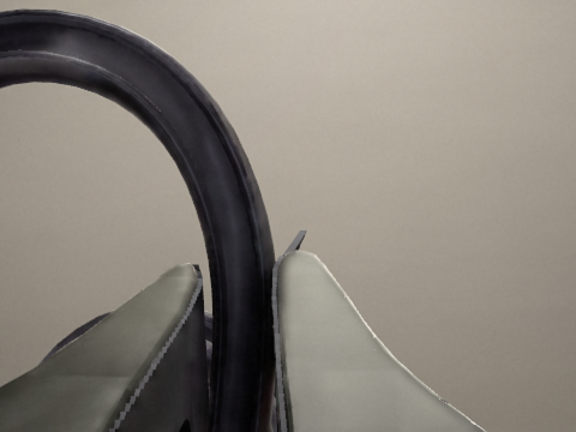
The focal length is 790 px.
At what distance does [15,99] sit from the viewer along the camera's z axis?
154.0 centimetres

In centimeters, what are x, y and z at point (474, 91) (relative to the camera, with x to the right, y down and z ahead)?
(36.8, -24.5, 155.5)

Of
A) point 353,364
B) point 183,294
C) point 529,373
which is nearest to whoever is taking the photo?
point 353,364

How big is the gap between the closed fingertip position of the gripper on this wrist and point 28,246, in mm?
1421

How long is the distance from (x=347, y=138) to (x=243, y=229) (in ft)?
4.725

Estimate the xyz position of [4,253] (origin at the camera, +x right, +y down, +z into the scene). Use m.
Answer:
(-0.509, 0.068, 1.431)

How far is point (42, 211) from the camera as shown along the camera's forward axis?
4.789 ft

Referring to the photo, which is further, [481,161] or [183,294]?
[481,161]

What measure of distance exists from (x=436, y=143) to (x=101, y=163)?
636mm

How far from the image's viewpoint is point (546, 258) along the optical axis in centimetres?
143.6

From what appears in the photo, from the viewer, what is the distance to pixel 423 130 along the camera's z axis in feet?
5.002

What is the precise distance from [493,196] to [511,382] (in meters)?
0.345

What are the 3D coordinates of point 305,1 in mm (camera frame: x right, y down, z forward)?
(36, -439, 1624)

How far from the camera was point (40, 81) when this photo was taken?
0.289 feet

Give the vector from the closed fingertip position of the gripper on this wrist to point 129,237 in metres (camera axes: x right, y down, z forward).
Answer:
(-0.283, 0.028, 1.350)

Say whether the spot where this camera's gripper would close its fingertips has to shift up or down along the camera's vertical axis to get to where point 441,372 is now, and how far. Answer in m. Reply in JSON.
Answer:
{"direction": "down", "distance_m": 0.260}

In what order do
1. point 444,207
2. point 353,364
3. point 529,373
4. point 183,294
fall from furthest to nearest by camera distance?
point 444,207, point 529,373, point 183,294, point 353,364

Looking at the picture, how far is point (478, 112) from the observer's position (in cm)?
153.9

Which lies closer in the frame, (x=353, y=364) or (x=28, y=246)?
(x=353, y=364)

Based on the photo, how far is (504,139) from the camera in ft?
4.983

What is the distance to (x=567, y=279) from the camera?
142.3 centimetres

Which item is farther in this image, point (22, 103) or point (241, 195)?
point (22, 103)

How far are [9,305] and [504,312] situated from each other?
87.4 cm

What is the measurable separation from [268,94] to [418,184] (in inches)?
13.42

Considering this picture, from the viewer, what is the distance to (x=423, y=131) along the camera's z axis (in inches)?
59.98

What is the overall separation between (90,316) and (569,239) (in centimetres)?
87.5

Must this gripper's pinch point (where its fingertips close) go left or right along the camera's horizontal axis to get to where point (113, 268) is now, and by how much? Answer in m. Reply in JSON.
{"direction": "left", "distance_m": 0.307}
